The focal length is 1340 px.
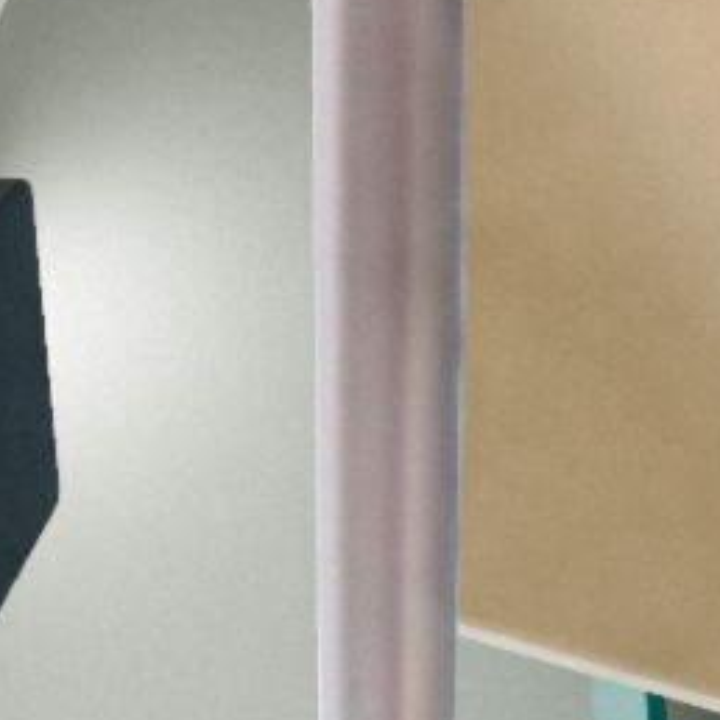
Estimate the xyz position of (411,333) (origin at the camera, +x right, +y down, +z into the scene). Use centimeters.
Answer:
(0.4, -0.2, 10.5)

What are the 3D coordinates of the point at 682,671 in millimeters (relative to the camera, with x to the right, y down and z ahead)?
(151, 144, 639)

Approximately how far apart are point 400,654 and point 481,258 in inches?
14.98

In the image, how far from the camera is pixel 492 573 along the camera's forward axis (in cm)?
64.2

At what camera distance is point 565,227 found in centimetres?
46.3

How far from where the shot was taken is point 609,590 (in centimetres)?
61.4

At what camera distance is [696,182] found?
16.73 inches

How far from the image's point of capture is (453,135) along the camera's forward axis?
98 millimetres

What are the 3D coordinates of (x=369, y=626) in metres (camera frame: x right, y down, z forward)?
(0.001, 0.022, 0.118)

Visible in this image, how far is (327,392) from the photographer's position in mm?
109

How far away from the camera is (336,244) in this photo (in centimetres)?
10.3

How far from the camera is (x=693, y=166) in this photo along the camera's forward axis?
1.379ft

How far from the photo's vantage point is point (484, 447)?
1.884ft

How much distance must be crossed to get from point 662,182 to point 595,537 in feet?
0.679
